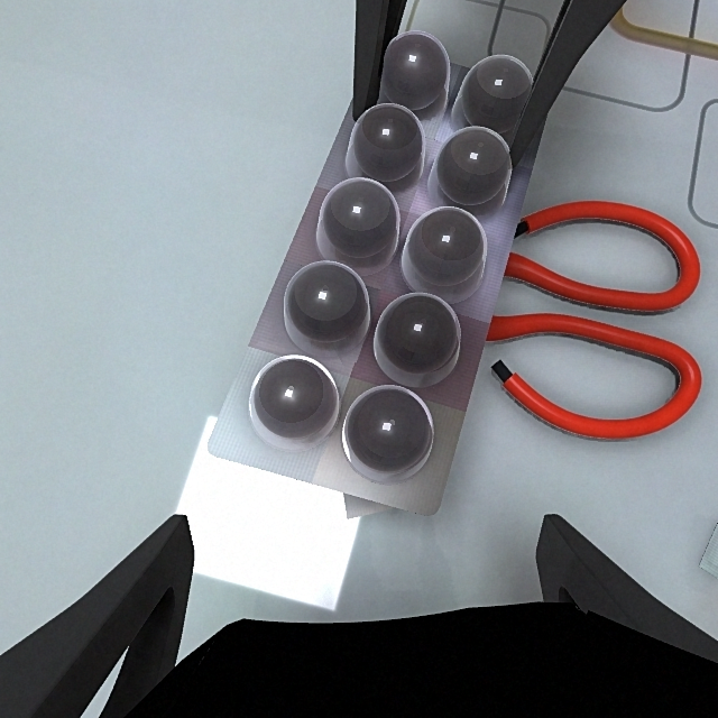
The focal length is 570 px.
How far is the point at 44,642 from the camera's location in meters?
0.083

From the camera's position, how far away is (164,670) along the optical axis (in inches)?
4.44

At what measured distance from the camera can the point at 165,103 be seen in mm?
277

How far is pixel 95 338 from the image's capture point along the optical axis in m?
0.246

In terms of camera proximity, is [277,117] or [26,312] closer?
[26,312]

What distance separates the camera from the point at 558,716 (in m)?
0.018

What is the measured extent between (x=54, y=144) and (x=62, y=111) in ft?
0.059

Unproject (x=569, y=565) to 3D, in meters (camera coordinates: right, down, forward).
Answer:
(0.041, 0.040, 0.111)

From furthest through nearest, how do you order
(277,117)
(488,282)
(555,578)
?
(277,117) > (488,282) > (555,578)

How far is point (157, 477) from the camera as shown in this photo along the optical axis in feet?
0.759

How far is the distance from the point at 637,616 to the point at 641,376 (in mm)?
176

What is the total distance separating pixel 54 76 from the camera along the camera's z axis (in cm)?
28.1

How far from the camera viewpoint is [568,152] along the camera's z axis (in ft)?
0.895

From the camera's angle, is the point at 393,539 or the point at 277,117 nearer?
the point at 393,539

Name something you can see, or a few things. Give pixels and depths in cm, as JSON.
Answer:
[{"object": "red handled scissors", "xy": [660, 421], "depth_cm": 22.9}]

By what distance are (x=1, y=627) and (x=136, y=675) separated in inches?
5.79

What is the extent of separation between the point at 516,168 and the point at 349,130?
0.190 feet

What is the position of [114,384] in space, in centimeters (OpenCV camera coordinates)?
(-10.2, 1.1, 24.1)
